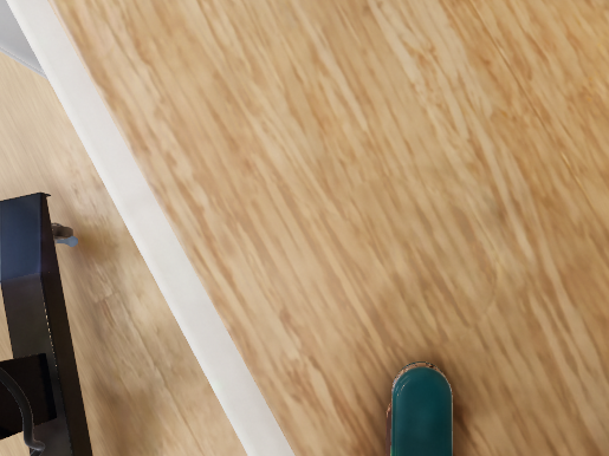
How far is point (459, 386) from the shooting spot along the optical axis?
0.16 metres

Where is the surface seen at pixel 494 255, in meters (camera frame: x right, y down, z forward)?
(0.070, 0.010, 0.166)

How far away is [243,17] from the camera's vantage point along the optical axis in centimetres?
19.5

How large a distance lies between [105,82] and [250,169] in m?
0.06

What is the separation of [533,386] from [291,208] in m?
0.11

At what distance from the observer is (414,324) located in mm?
169

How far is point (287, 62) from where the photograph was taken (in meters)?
0.19

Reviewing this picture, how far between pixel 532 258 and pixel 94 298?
0.95 metres

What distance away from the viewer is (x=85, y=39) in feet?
0.67

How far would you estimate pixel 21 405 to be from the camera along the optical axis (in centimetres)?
71.7

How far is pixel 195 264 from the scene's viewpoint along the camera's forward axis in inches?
7.37

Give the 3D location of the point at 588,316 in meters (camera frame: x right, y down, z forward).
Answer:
(0.102, 0.032, 0.158)

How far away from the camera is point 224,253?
0.19 metres

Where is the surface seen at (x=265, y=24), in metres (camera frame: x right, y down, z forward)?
(-0.012, -0.075, 0.193)

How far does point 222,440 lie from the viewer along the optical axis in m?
0.91

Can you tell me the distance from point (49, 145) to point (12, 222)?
8.28 inches
